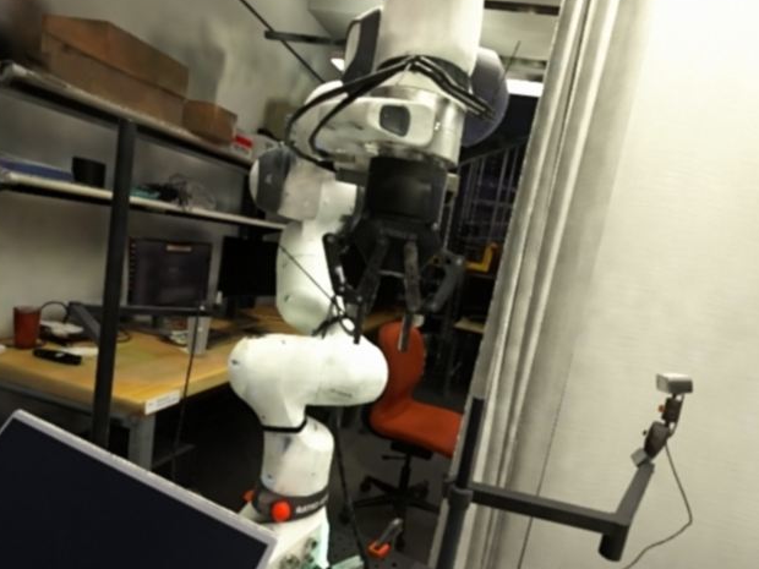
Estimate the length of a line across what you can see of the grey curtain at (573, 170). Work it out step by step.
Actual span ~ 22.3 cm
Opposite edges: (525, 160), (614, 180)
Apparent span = sqrt((614 - 525)**2 + (180 - 160)**2) = 91 px
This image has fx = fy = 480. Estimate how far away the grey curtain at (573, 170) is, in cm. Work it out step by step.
Distance = focal length * actual span / apparent span = 480 * 22.3 / 91 = 117.6 cm
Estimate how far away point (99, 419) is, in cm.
73.8
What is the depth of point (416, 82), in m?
0.392
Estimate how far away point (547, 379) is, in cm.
123.1
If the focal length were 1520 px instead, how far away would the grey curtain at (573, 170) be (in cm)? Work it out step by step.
Distance = focal length * actual span / apparent span = 1520 * 22.3 / 91 = 372.5 cm
